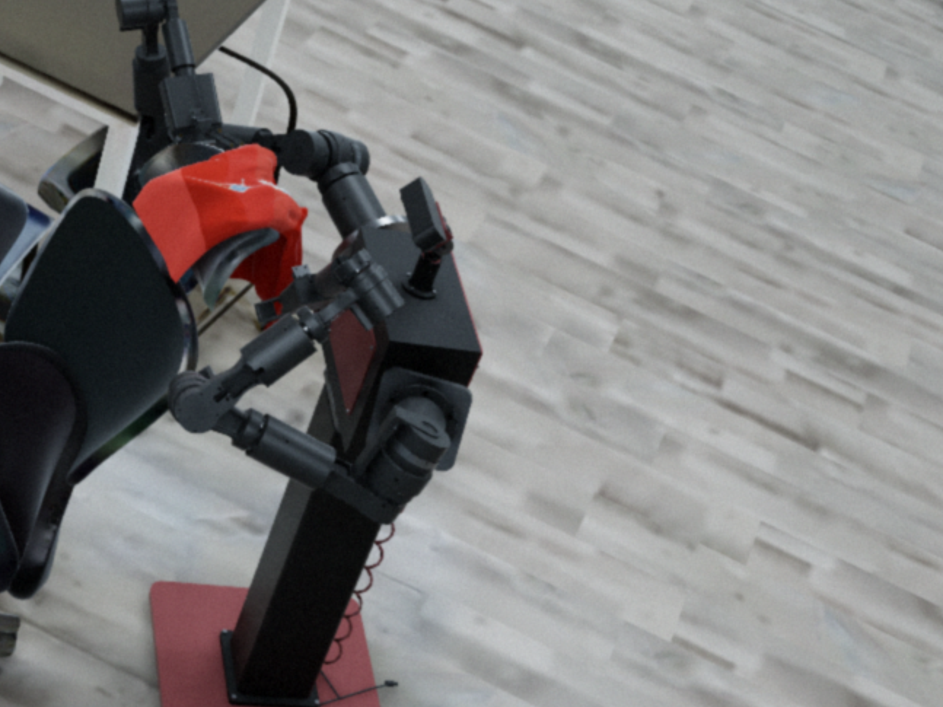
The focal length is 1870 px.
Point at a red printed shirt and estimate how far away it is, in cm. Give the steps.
Position in the image: (185, 206)
Edge pixels: (166, 264), (291, 197)
Size in the image = √((291 - 166)² + (264 - 197)²) = 142 px
Actual size ≈ 23.9 cm
Depth = focal length · actual size / size in the image = 1870 · 23.9 / 142 = 314.7 cm
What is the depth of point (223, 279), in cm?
307.9
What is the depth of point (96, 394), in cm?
331.7
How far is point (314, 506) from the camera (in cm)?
346.4
